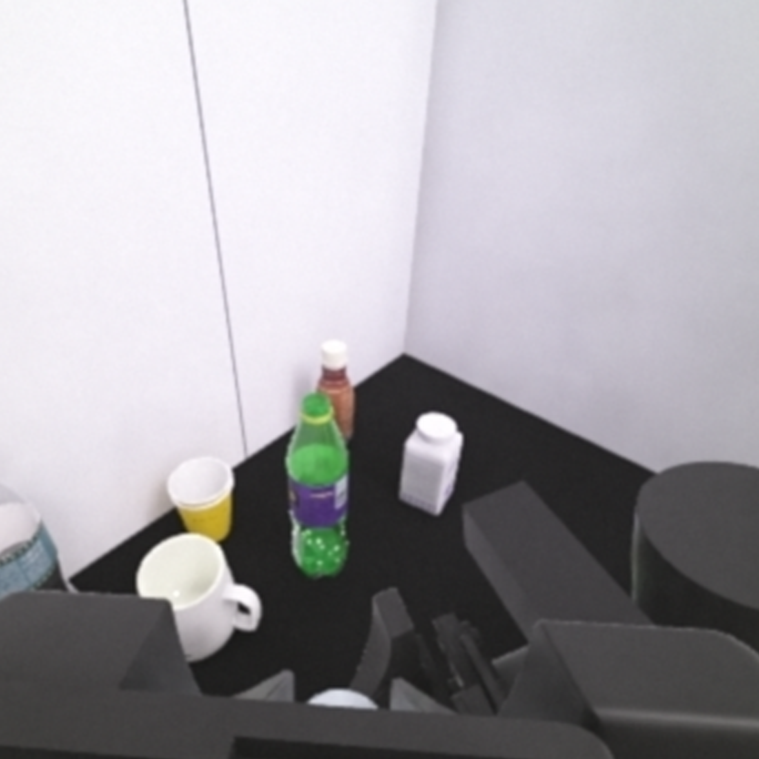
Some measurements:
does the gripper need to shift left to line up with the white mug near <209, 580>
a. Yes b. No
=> a
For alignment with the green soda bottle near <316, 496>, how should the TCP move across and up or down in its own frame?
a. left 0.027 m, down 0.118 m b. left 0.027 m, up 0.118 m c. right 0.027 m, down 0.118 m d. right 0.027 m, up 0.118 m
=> a
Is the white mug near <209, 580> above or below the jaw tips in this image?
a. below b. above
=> b
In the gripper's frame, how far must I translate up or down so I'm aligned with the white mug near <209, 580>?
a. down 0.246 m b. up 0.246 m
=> a
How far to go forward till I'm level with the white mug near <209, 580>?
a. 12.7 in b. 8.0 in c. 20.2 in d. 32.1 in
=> a
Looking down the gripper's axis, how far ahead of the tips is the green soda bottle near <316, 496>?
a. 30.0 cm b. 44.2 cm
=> a
